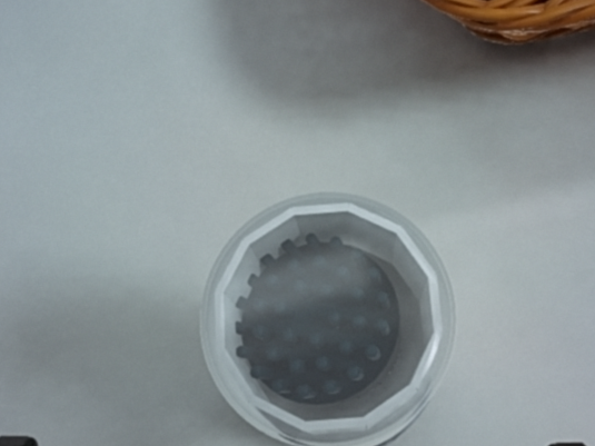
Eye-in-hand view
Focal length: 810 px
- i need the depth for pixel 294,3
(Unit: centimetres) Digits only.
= 31
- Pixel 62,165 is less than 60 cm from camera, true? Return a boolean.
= True
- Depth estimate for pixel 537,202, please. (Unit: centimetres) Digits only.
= 28
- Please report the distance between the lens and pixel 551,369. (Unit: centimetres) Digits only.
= 26
